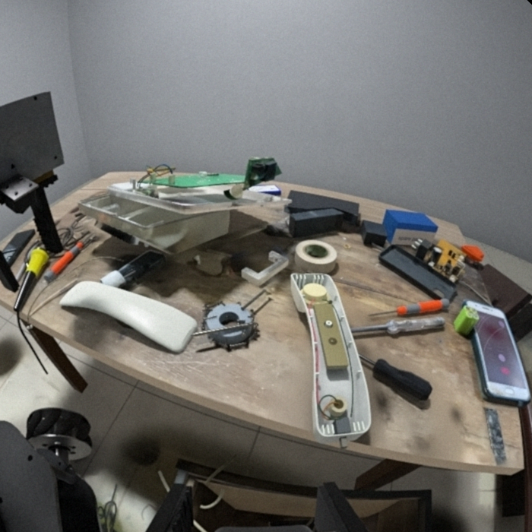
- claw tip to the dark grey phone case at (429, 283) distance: 0.403 m
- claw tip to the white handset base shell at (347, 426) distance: 0.116 m
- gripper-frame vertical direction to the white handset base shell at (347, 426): up
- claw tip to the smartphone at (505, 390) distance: 0.318 m
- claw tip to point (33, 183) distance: 0.291 m
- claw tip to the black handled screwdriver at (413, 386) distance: 0.196 m
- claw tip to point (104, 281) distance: 0.324 m
